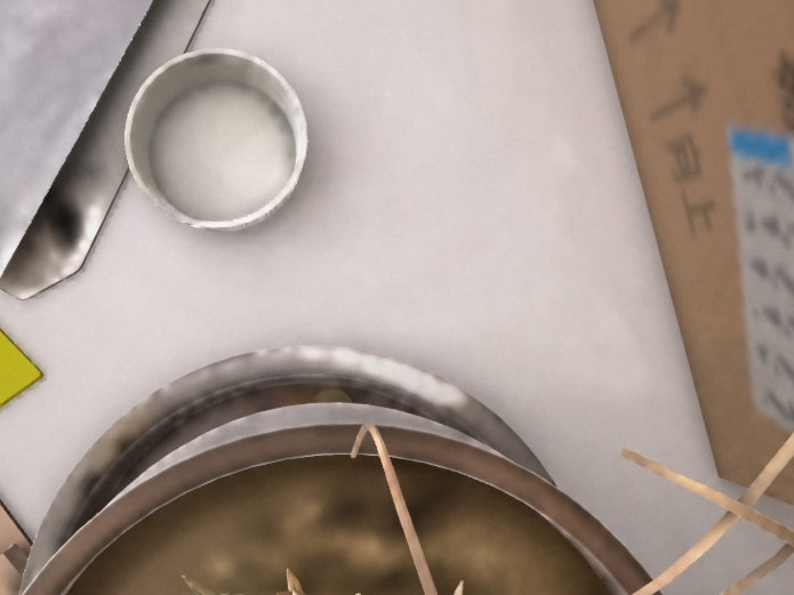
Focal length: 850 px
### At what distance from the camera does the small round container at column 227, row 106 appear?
Approx. 45 cm

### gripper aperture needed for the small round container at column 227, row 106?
Approx. 9 cm

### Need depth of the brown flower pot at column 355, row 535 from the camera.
Approx. 26 cm

